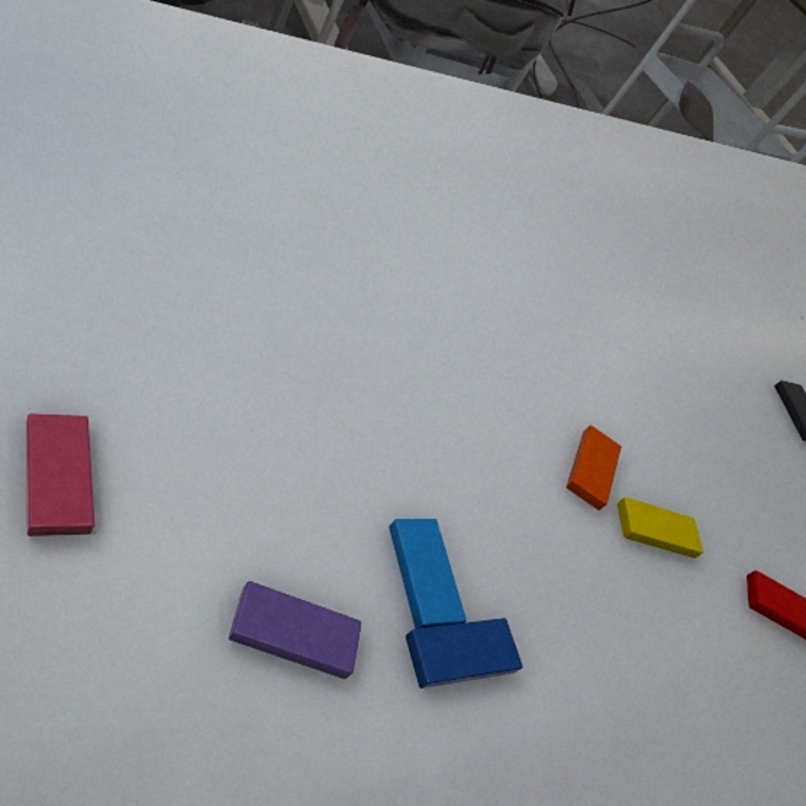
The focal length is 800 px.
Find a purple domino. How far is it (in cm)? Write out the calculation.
Location: (303, 629)
Opposite edges: (236, 609), (356, 650)
Size in pixels = sqrt((356 - 236)^2 + (650 - 609)^2) = 127 px
Physical size ≈ 4.3 cm
Distance from the camera = focal length * physical size / size in pixels = 800 * 4.3 / 127 = 27.1 cm
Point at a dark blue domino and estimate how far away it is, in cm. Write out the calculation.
Location: (492, 644)
Opposite edges: (459, 623), (469, 681)
Size in pixels = sqrt((469 - 459)^2 + (681 - 623)^2) = 59 px
Physical size ≈ 2.1 cm
Distance from the camera = focal length * physical size / size in pixels = 800 * 2.1 / 59 = 28.5 cm
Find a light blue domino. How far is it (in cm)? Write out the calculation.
Location: (419, 554)
Opposite edges: (412, 519), (441, 626)
Size in pixels = sqrt((441 - 412)^2 + (626 - 519)^2) = 111 px
Physical size ≈ 4.3 cm
Distance from the camera = focal length * physical size / size in pixels = 800 * 4.3 / 111 = 31.0 cm
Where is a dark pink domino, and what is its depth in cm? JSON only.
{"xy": [51, 439], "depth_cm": 26.9}
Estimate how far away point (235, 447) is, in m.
0.309
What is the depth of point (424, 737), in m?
0.273
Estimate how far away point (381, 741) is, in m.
0.266
